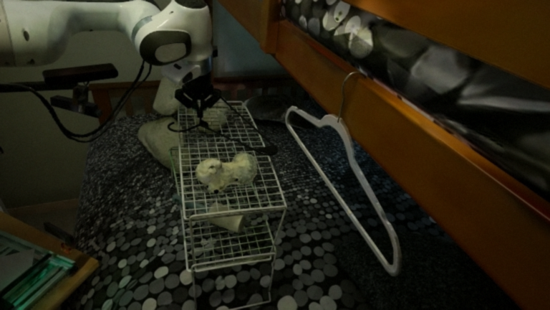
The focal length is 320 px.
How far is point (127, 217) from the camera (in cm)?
117.6
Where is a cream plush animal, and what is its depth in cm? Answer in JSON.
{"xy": [238, 174], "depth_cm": 80.1}
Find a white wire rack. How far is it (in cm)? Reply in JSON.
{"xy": [190, 229], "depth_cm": 74.3}
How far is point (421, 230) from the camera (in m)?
1.26
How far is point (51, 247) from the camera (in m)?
1.05
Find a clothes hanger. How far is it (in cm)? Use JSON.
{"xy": [342, 129], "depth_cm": 54.9}
